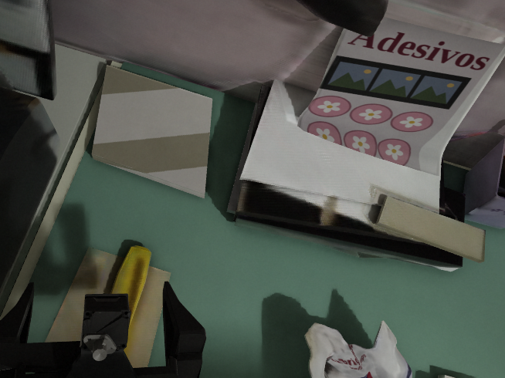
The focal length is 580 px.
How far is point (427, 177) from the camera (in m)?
0.664
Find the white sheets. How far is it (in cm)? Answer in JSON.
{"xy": [354, 180], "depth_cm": 64.6}
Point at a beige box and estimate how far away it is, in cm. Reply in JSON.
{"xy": [443, 237], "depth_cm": 62.9}
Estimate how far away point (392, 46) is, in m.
0.553
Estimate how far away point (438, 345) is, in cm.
66.0
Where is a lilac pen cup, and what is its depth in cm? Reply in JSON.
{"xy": [487, 210], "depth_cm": 67.3}
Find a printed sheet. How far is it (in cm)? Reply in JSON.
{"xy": [394, 80], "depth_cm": 58.4}
